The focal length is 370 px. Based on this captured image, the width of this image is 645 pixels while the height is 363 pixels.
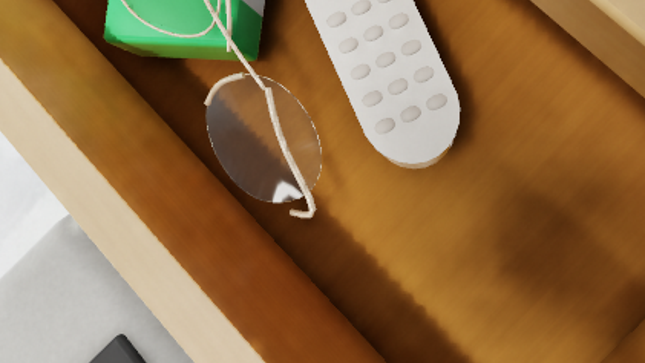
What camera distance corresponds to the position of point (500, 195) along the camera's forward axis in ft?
0.494

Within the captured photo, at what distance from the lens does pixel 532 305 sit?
0.145 m

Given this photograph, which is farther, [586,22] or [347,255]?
[347,255]

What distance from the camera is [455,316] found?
15.4cm

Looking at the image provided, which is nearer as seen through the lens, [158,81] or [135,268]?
[135,268]

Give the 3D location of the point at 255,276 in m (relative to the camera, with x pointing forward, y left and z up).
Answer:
(0.141, 0.022, -0.034)

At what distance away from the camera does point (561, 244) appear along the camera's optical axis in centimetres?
14.2

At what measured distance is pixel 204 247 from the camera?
5.25 inches

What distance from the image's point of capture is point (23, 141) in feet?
0.441

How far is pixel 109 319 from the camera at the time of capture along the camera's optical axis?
0.377 m

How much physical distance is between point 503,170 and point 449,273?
51mm

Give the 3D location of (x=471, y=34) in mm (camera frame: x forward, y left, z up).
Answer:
(157, -68, 66)

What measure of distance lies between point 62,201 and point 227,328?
0.065 m

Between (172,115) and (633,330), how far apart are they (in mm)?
228

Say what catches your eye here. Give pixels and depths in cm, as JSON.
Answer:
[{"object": "white remote control", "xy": [354, 11], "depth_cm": 14.7}]

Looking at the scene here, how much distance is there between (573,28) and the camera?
5.9 centimetres

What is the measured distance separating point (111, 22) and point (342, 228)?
0.136 metres

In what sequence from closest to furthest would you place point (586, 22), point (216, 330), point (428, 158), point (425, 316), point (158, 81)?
1. point (586, 22)
2. point (216, 330)
3. point (428, 158)
4. point (425, 316)
5. point (158, 81)
